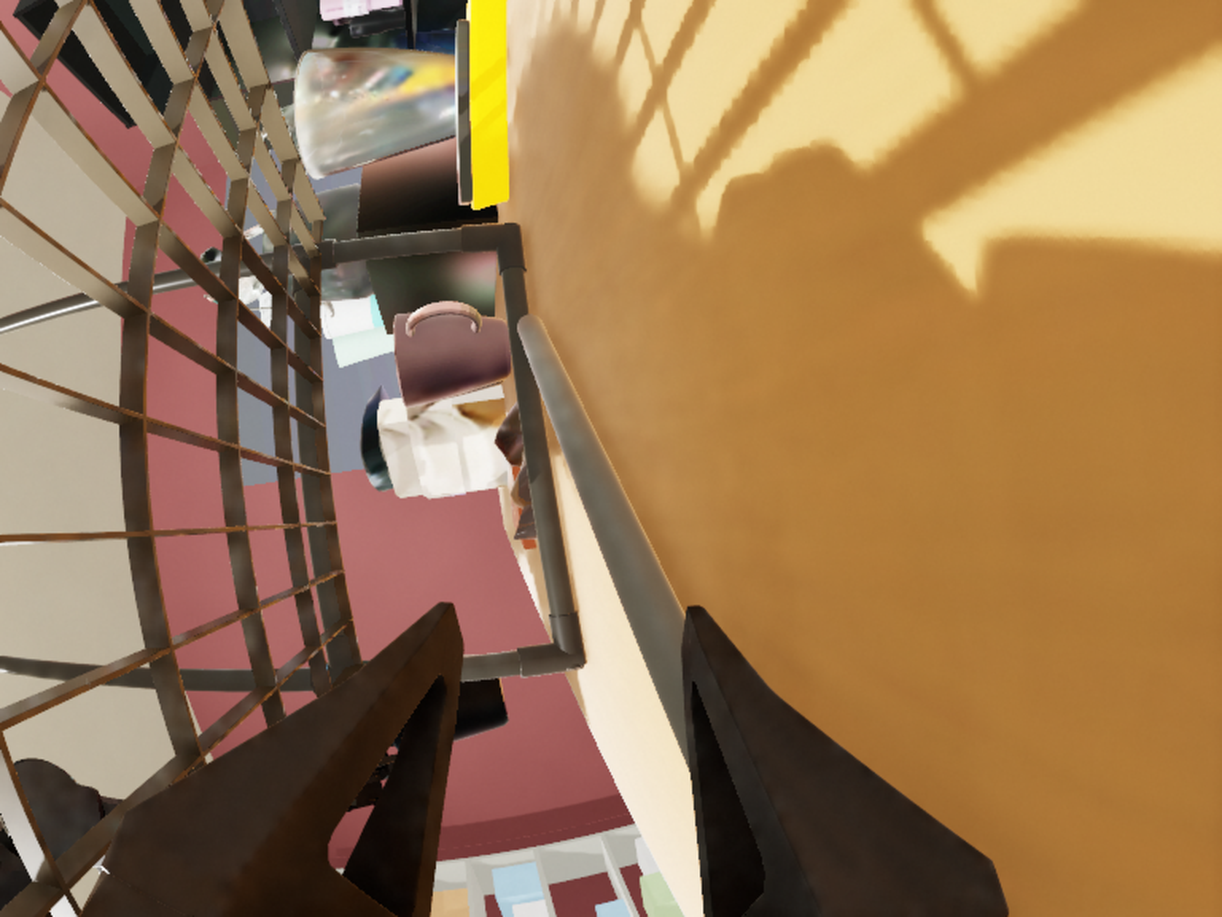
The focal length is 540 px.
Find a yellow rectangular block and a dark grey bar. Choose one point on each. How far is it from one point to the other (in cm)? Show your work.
Yellow rectangular block: pixel (492, 145), depth: about 34.1 cm
Dark grey bar: pixel (624, 545), depth: about 14.4 cm
Offset across the image: about 26.5 cm
Depth offset = 34.1 - 14.4 = 19.7 cm
Total distance = sqrt(offset across the image^2 + depth offset^2) = sqrt(26.5^2 + 19.7^2) = 33.0 cm
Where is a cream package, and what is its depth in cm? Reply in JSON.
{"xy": [433, 473], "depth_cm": 64.9}
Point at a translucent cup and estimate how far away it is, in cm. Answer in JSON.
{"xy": [373, 86], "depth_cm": 34.3}
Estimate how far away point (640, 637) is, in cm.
12.4
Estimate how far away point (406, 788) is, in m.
0.081
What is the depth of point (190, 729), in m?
0.087
